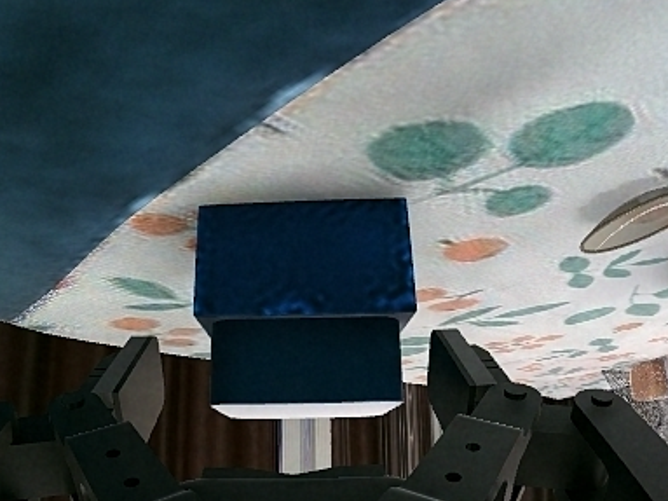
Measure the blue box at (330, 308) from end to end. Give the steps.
Actual size ≈ 6.2 cm
Opposite edges: (193, 312), (416, 306)
Size in pixels = √((416 − 193)² + (312 − 306)²) = 223 px
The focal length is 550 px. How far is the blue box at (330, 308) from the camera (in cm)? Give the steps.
Distance from the camera = focal length × actual size / size in pixels = 550 × 6.2 / 223 = 15.3 cm
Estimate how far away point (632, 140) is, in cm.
12.7
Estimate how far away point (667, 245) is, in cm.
19.9
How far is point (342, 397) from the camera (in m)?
0.15
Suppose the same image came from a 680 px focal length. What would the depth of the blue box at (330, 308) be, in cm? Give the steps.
Distance from the camera = focal length × actual size / size in pixels = 680 × 6.2 / 223 = 18.9 cm
